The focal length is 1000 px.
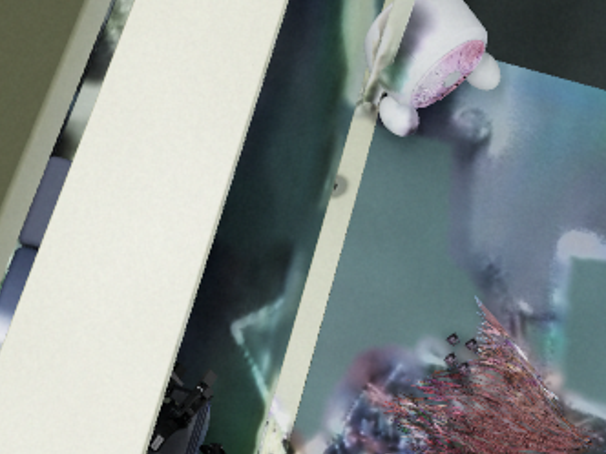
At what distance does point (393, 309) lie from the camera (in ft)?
5.510

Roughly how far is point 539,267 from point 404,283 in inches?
9.50

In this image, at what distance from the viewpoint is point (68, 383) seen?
3.664ft

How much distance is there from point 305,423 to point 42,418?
58.1cm

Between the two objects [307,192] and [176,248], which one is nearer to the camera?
[176,248]

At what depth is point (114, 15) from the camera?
1.835 meters

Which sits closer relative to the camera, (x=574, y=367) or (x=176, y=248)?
(x=176, y=248)

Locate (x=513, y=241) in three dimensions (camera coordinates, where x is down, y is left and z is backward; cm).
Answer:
(2.6, -36.7, -175.0)

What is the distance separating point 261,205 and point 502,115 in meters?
0.481

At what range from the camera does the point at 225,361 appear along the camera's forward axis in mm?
1618

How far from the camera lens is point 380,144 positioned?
5.887ft

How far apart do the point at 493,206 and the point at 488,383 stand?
1.051 ft

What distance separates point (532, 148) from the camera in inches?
71.81

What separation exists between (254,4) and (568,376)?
815mm

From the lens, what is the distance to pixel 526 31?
280.4 centimetres

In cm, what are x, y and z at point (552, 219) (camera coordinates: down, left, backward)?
(-1.3, -43.9, -177.4)

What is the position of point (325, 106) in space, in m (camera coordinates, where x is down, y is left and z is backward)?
(-0.217, -0.041, -1.816)

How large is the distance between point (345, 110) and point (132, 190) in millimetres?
688

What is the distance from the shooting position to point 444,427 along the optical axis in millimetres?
1607

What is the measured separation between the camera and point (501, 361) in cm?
166.4
